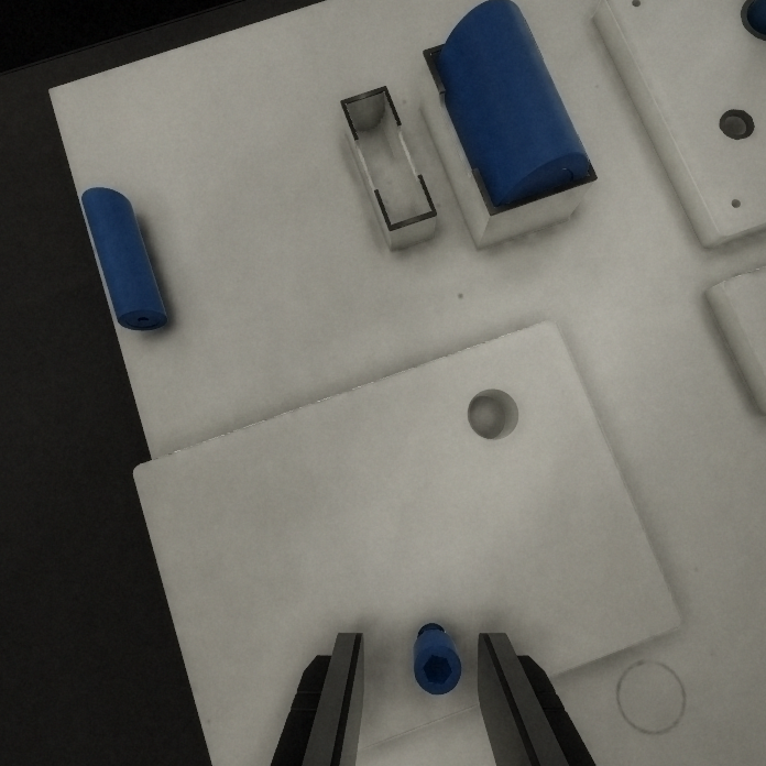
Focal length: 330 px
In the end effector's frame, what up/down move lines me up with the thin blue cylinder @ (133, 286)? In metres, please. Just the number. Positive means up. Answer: 0.112
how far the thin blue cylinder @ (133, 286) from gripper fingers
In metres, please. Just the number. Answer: 0.154
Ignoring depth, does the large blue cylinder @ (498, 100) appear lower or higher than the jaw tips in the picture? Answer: higher
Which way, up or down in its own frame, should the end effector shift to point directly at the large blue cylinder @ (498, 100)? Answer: up
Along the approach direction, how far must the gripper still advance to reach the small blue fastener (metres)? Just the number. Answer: 0.006
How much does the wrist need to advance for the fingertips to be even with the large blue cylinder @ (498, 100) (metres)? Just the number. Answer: 0.029
